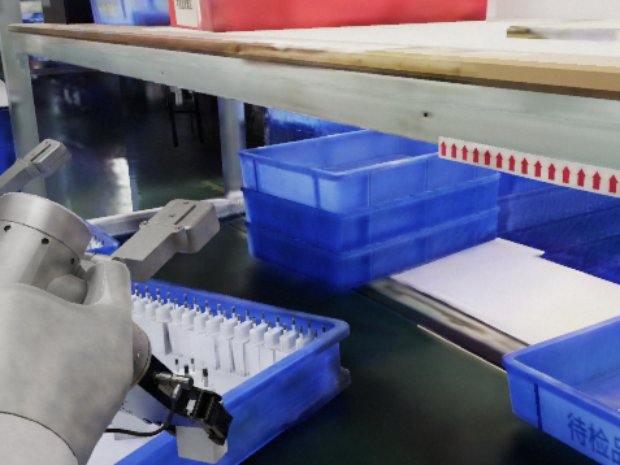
what is distance of the stacked blue tray at <460, 198> to the camera
(in centimetres)
150.2 centimetres
Let me check the distance from the blue crate at <585, 403> to the stacked blue tray at <460, 198>. (in centimetres)
73.0 centimetres
Let me know the depth of the blue crate at <585, 403>. (in centimetres)
81.4 centimetres
